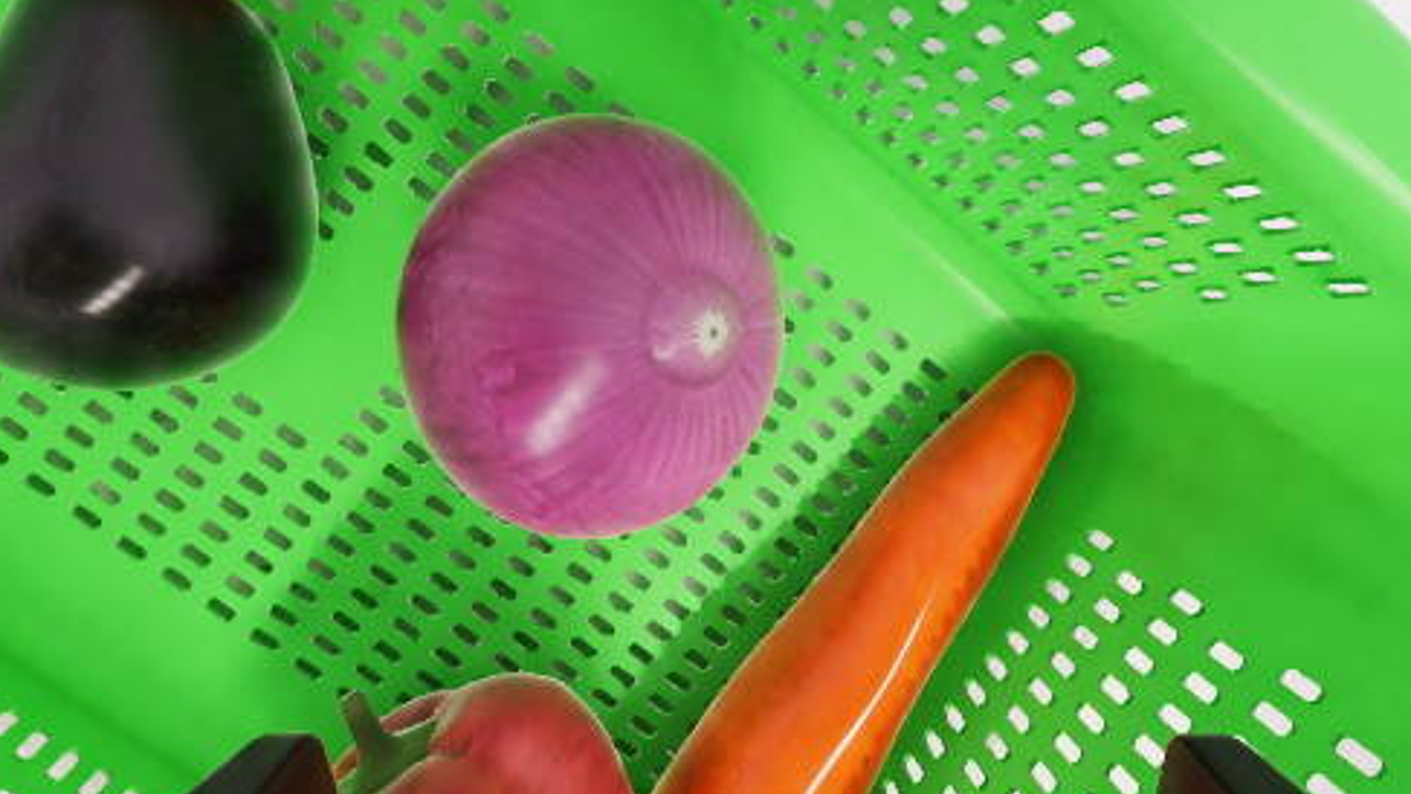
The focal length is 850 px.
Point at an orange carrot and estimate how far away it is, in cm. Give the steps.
Position in the image: (974, 488)
Opposite edges: (782, 617), (915, 699)
Size in pixels = √((915 - 782)² + (699 - 617)²) = 156 px
Actual size ≈ 3.1 cm
Depth = focal length × actual size / size in pixels = 850 × 3.1 / 156 = 16.9 cm
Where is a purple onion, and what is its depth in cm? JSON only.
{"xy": [534, 273], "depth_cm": 12.7}
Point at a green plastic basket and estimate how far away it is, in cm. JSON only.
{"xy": [1345, 439], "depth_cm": 14.0}
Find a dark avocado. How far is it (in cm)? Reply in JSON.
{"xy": [56, 215], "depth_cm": 12.5}
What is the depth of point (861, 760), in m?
0.169
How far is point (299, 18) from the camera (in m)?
0.180
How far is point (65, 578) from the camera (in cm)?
18.4
